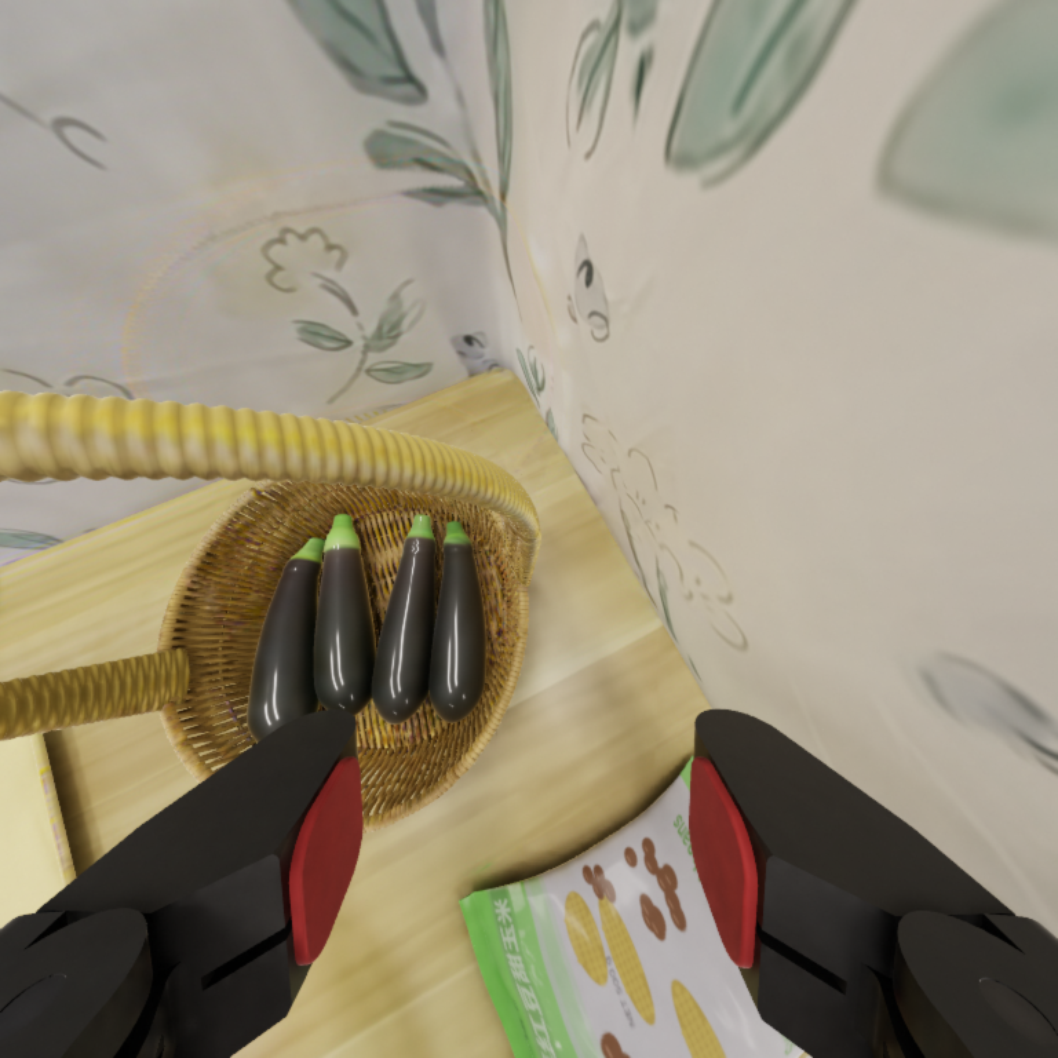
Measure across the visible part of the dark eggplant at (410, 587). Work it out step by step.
Actual span ~ 16.1 cm
Edges: (396, 724), (418, 514)
Span in the image = sqrt((418 - 396)**2 + (724 - 514)**2) = 211 px
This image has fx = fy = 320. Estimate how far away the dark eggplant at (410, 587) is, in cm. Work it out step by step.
Distance from the camera = focal length * actual span / span in the image = 320 * 16.1 / 211 = 24.4 cm
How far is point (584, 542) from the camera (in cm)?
32.2
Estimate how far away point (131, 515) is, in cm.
33.1
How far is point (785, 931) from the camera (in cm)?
6.3
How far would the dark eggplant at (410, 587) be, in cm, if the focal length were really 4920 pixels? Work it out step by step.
Distance from the camera = focal length * actual span / span in the image = 4920 * 16.1 / 211 = 375.4 cm
